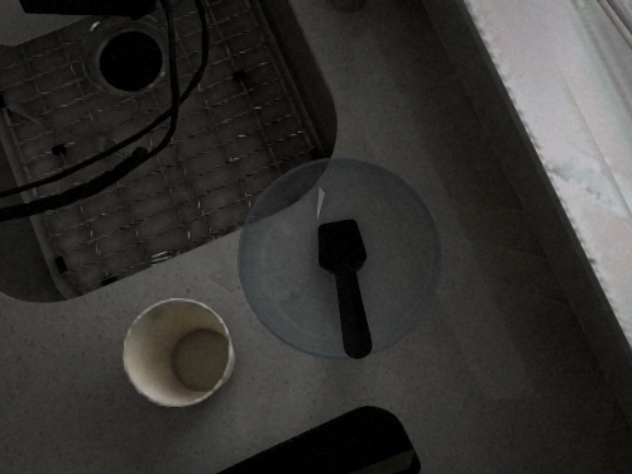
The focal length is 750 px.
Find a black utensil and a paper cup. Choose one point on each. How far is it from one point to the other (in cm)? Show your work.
Black utensil: at (349, 245), depth ≈ 72.6 cm
Paper cup: at (192, 343), depth ≈ 71.1 cm
Difference in the image plane ≈ 17.6 cm
Depth difference = 72.6 − 71.1 = 1.5 cm
Distance = √(difference in the image plane² + depth difference²) = √(17.6² + 1.5²) = 17.7 cm
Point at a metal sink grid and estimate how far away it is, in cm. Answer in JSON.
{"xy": [239, 79], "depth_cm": 99.3}
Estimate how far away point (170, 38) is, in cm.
47.5
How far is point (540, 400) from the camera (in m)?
0.706
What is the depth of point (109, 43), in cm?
104.9
